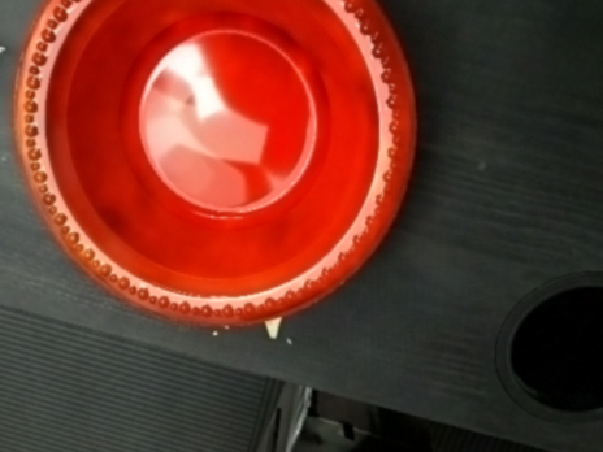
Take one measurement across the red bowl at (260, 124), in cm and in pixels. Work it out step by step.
Real size: about 17.8 cm
Edge pixels: (15, 136), (415, 136)
Size in pixels = 415 - 15 = 400 px
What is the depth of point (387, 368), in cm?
40.6
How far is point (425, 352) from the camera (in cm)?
39.9
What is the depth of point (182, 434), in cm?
133.6
